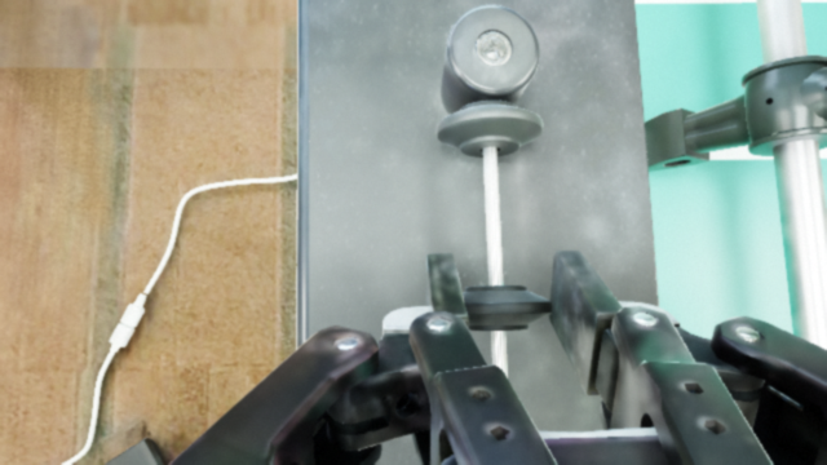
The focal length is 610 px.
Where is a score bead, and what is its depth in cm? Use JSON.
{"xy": [483, 305], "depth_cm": 16.3}
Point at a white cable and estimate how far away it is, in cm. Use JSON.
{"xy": [132, 319], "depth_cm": 100.4}
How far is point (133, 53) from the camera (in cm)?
109.4
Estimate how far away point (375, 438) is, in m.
0.12
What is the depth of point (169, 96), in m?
1.08
